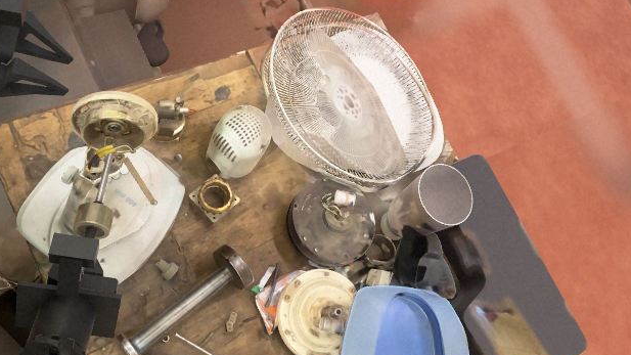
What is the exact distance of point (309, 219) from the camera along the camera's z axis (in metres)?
1.141

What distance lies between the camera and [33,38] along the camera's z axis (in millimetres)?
1945

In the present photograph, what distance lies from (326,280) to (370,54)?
55.3 centimetres

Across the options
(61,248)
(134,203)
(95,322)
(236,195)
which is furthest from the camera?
(236,195)

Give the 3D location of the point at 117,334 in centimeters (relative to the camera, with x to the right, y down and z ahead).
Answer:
(-34.3, 27.0, 102.6)

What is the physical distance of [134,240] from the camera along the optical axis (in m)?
1.048

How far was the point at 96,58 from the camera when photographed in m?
2.143

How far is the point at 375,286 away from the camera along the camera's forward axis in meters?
1.097

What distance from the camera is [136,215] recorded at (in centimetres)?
105.6

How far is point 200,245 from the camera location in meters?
1.125

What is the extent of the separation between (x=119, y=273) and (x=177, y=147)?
27.6 centimetres

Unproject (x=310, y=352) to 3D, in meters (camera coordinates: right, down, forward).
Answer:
(-0.009, 0.318, 1.081)

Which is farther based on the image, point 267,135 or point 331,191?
point 331,191

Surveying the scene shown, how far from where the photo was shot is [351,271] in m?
1.165

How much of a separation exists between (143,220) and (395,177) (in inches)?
20.17

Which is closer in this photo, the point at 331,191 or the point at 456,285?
the point at 331,191

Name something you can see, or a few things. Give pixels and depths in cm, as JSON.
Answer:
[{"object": "silver metal cup", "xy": [416, 212], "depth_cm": 109.8}, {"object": "white wire fan guard", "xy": [332, 108], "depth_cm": 127.7}, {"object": "white vented motor cover", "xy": [227, 150], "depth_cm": 108.2}, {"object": "metallic rotor", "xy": [91, 223], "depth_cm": 70.0}]

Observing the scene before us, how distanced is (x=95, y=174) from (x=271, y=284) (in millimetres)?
431
